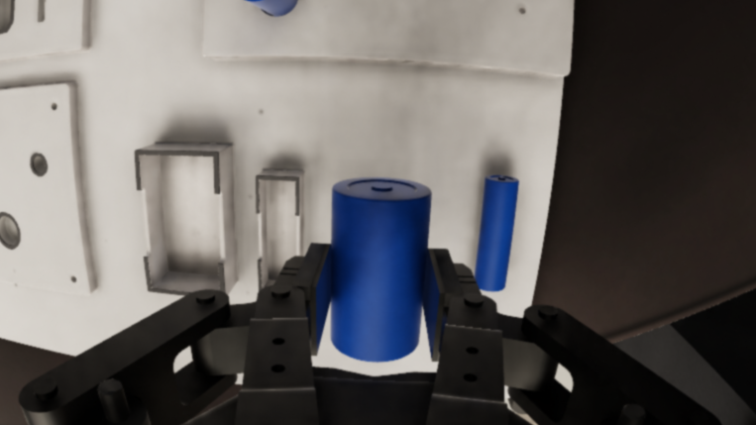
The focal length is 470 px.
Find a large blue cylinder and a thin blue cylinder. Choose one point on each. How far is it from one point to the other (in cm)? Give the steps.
Large blue cylinder: at (382, 290), depth: about 14.9 cm
Thin blue cylinder: at (488, 258), depth: about 19.6 cm
Offset in the image plane: about 4.8 cm
Depth offset = 19.6 - 14.9 = 4.7 cm
Straight-line distance = sqrt(offset in the image plane^2 + depth offset^2) = sqrt(4.8^2 + 4.7^2) = 6.7 cm
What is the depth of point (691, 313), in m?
0.224
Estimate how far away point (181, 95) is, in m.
0.195
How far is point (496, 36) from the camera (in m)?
0.170
